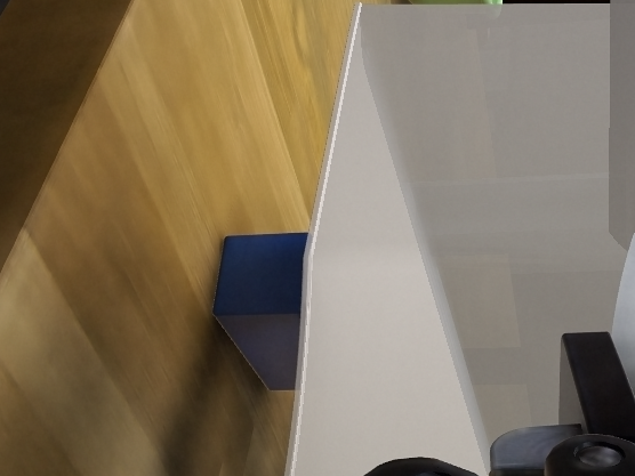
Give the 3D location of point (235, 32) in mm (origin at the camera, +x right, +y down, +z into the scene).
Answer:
(-28, -70, 384)

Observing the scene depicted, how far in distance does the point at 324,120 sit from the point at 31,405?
0.272m

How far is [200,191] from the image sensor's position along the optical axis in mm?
346

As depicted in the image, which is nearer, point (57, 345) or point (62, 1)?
point (57, 345)

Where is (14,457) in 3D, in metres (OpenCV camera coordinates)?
(-0.063, 0.046, 0.237)

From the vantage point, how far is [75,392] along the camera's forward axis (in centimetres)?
26.4

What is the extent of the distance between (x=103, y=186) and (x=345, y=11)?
284 mm

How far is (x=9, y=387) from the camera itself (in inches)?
9.32

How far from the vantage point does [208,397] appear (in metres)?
0.344

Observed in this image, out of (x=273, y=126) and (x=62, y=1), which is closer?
(x=62, y=1)

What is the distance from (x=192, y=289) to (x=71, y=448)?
8.4cm

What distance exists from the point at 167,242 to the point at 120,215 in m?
0.030

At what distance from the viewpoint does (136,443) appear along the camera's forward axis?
11.57 inches

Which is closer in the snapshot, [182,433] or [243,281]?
[182,433]

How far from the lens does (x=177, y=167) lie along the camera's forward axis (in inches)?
12.96

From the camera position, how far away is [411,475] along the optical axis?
120 millimetres

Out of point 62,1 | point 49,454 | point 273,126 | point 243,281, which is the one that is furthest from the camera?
point 273,126

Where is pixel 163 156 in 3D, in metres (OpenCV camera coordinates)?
(-0.043, -0.023, 0.320)

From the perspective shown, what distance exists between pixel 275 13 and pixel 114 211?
166mm

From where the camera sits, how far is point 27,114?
27.6cm

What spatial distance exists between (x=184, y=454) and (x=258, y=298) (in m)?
0.053

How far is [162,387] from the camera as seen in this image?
31.2 cm

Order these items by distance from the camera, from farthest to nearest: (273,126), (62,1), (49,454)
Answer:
(273,126)
(62,1)
(49,454)
